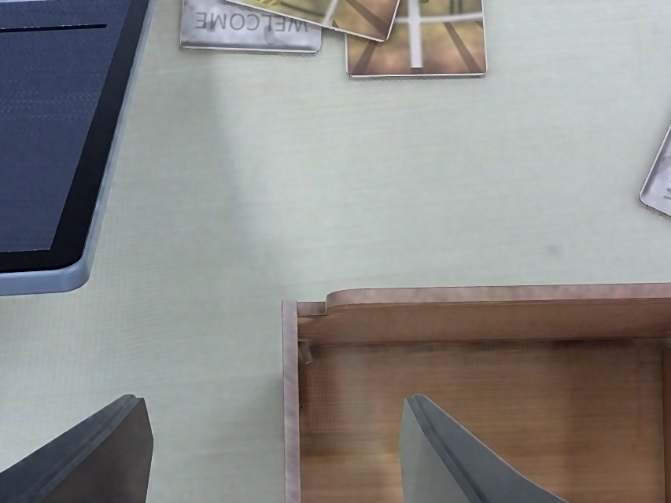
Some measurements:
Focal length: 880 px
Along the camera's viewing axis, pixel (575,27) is 0.34m out.
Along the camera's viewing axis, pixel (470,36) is 0.34m out.
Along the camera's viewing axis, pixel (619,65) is 0.34m out.
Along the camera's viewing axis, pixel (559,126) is 0.34m out.
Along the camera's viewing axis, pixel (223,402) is 0.31m out.
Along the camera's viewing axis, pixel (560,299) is 0.17m out.
